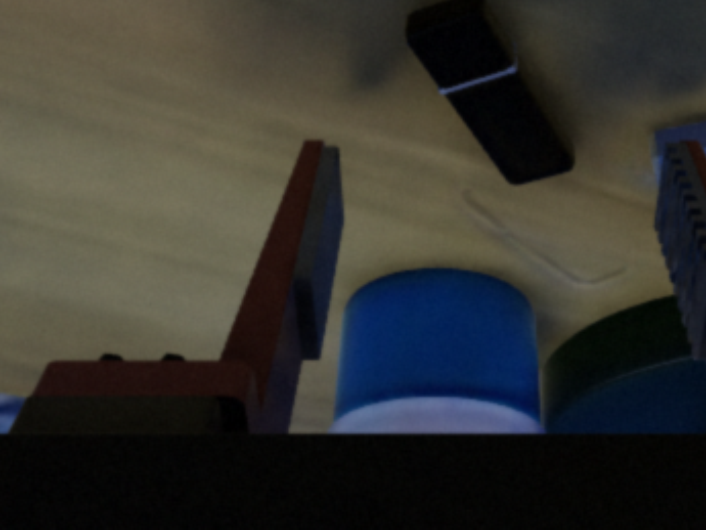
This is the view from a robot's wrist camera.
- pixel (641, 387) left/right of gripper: Right
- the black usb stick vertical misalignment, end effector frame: Up 26 millimetres
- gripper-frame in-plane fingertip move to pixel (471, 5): Left 6 millimetres, up 30 millimetres
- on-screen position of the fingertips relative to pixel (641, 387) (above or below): Above
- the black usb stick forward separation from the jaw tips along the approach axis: 17 millimetres
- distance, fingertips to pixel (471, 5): 36 millimetres
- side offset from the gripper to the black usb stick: Left 6 millimetres
